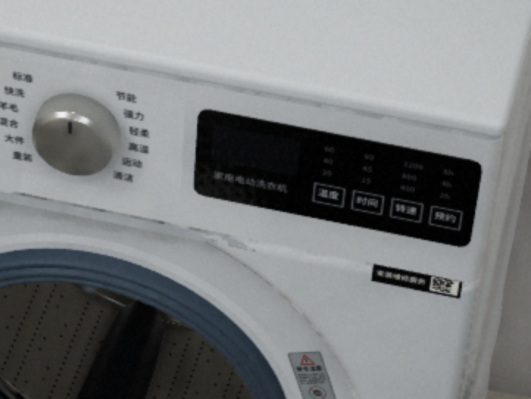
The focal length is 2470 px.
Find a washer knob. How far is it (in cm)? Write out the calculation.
Position in the image: (68, 124)
Opposite edges: (36, 115), (114, 154)
Size in the image = sqrt((114 - 36)^2 + (154 - 115)^2) = 87 px
True size ≈ 6.4 cm
Depth = focal length * true size / size in the image = 2470 * 6.4 / 87 = 181.7 cm
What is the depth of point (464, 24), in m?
1.810
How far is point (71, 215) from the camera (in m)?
1.928
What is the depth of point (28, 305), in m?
2.433
